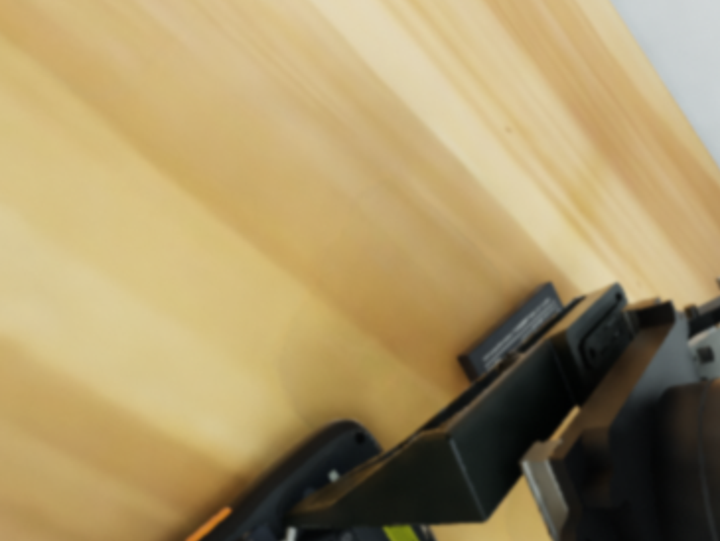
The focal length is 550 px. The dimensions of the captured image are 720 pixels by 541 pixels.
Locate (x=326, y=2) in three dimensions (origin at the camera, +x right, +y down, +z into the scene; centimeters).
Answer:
(-1.2, -11.0, 24.9)

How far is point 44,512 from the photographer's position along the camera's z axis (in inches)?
5.97

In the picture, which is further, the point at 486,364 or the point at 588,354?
the point at 486,364

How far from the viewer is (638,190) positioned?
1.158ft

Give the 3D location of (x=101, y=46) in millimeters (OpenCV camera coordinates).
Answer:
(-81, -69, 194)

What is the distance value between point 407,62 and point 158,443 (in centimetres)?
19.6

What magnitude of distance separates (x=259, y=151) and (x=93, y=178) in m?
0.057

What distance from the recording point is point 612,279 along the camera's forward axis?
12.44 inches

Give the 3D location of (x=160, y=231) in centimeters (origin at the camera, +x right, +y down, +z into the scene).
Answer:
(-6.3, -1.1, 18.8)

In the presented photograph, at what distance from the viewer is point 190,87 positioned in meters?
0.207

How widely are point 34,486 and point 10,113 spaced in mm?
106

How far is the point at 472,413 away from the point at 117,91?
155mm

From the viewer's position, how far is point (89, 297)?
172 mm

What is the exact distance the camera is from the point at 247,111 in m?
0.216

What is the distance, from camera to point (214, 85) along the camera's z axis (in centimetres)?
21.1

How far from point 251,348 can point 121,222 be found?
56 millimetres

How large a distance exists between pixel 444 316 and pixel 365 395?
0.055 metres

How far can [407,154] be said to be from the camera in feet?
0.829

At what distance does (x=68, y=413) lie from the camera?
0.161 meters
